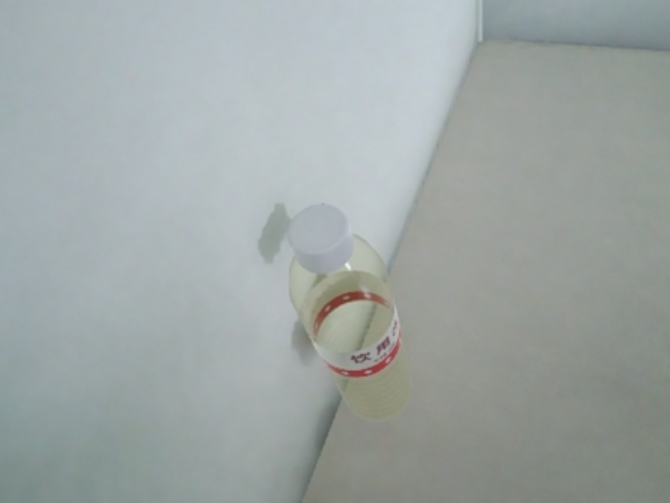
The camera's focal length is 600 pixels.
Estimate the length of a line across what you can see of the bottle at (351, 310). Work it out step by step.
Actual span ≈ 5.4 cm
Endpoints: (308, 334), (391, 290)
Span in the image = √((391 − 308)² + (334 − 290)²) = 94 px
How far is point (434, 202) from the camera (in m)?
0.56
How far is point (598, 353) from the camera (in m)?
0.45
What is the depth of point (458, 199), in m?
0.55
